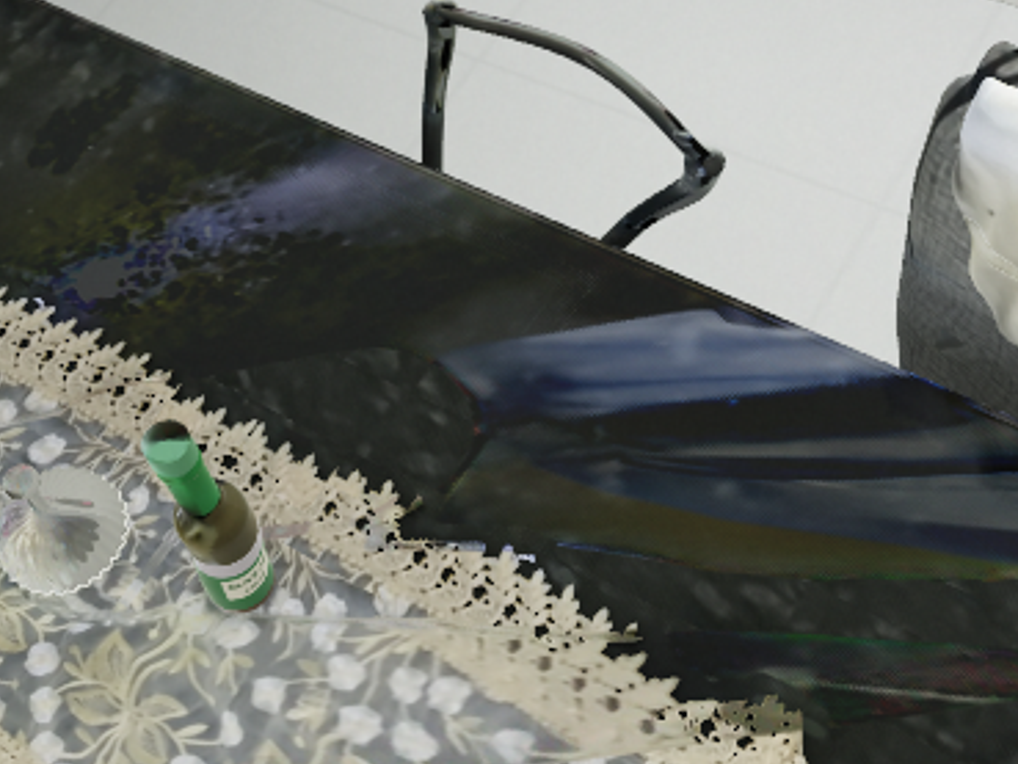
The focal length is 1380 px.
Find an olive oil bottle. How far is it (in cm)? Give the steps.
Pixel: (230, 564)
Edges: (188, 549), (254, 516)
Size in the image = sqrt((254 - 188)^2 + (549 - 516)^2) = 74 px
Real size: about 5.1 cm
Depth = focal length * real size / size in the image = 1380 * 5.1 / 74 = 95.1 cm
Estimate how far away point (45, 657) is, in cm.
105.2
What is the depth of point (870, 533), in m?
0.99
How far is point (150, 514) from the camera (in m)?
1.10
